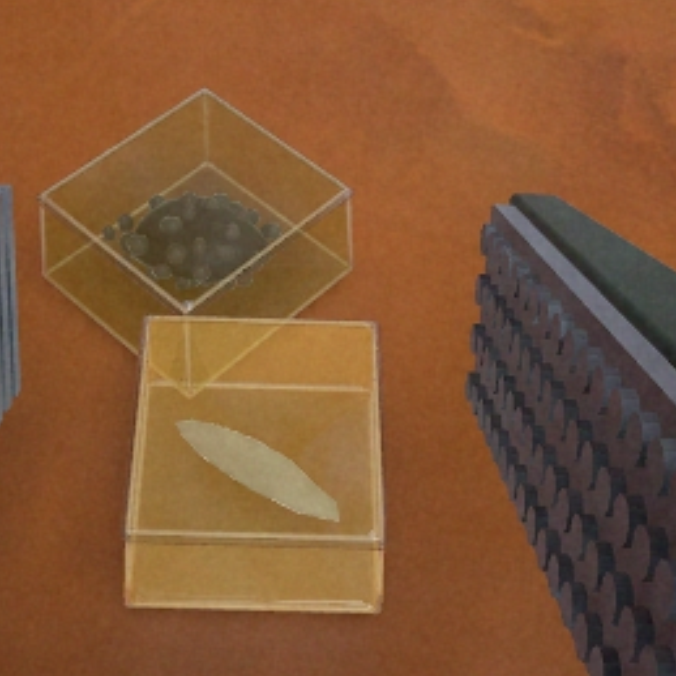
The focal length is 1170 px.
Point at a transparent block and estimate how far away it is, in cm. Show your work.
Position in the image: (254, 471)
Edge pixels: (253, 610), (262, 315)
Size in the image = √((262 − 253)² + (610 − 315)²) = 295 px
Real size ≈ 3.4 cm
Depth = focal length × real size / size in the image = 1170 × 3.4 / 295 = 13.5 cm
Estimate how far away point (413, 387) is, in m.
0.152
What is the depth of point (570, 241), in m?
0.097
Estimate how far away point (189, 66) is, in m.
0.186
